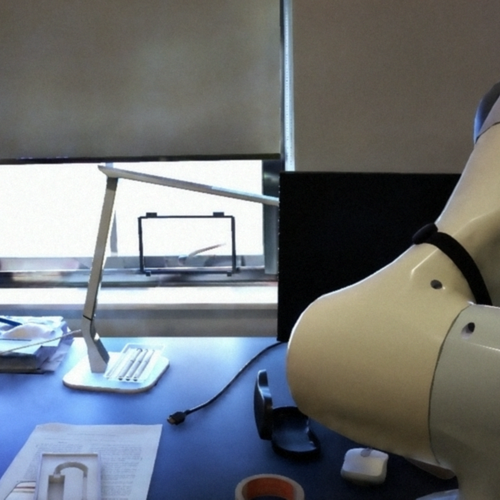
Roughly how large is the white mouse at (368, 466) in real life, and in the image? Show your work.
Actual span ~ 6.2 cm
Opposite edges: (343, 462), (386, 470)
Apparent span = sqrt((386 - 343)**2 + (470 - 462)**2) = 44 px
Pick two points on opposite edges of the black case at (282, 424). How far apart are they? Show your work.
Actual span ~ 13.8 cm
Opposite edges: (253, 394), (313, 457)
Apparent span = sqrt((313 - 253)**2 + (457 - 394)**2) = 87 px
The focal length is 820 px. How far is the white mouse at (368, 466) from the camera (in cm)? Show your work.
Depth = focal length * actual span / apparent span = 820 * 6.2 / 44 = 115.5 cm
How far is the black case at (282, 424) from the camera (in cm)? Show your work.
Depth = focal length * actual span / apparent span = 820 * 13.8 / 87 = 130.1 cm
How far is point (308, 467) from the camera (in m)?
1.242
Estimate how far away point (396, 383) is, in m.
0.518
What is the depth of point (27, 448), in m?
1.328
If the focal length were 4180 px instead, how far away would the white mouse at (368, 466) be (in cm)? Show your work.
Depth = focal length * actual span / apparent span = 4180 * 6.2 / 44 = 589.0 cm
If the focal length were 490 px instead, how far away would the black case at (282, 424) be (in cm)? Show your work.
Depth = focal length * actual span / apparent span = 490 * 13.8 / 87 = 77.7 cm
